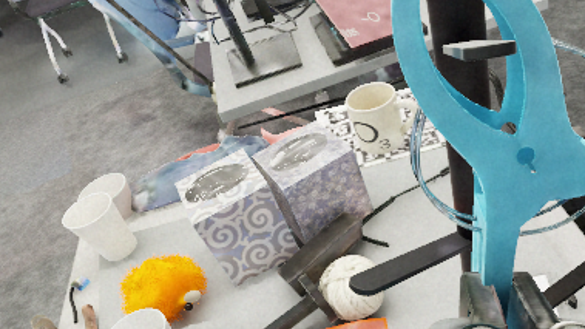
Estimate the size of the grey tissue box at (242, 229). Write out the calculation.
Physical size ≈ 17.2 cm
Edges: (210, 165), (263, 272)
Apparent size = sqrt((263 - 210)^2 + (272 - 165)^2) = 119 px
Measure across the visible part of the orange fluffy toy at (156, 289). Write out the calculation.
Physical size ≈ 11.3 cm
Edges: (120, 289), (206, 289)
Apparent size = 206 - 120 = 86 px
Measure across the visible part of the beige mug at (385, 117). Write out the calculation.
Physical size ≈ 12.3 cm
Edges: (374, 82), (396, 149)
Apparent size = sqrt((396 - 374)^2 + (149 - 82)^2) = 71 px
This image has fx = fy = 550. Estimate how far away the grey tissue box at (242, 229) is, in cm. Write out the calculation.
Depth = focal length * physical size / apparent size = 550 * 17.2 / 119 = 79.5 cm
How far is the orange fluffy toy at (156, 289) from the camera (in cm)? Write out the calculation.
Depth = focal length * physical size / apparent size = 550 * 11.3 / 86 = 72.3 cm
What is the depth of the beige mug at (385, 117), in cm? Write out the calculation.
Depth = focal length * physical size / apparent size = 550 * 12.3 / 71 = 95.3 cm
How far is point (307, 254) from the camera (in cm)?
75.1
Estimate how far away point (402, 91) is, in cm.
108.9
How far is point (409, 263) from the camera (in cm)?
22.7
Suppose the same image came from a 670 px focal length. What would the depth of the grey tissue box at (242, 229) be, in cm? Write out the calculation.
Depth = focal length * physical size / apparent size = 670 * 17.2 / 119 = 96.8 cm
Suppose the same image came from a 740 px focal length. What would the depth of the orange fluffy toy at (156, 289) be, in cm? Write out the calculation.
Depth = focal length * physical size / apparent size = 740 * 11.3 / 86 = 97.2 cm
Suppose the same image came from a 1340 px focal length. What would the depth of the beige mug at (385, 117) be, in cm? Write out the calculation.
Depth = focal length * physical size / apparent size = 1340 * 12.3 / 71 = 232.1 cm
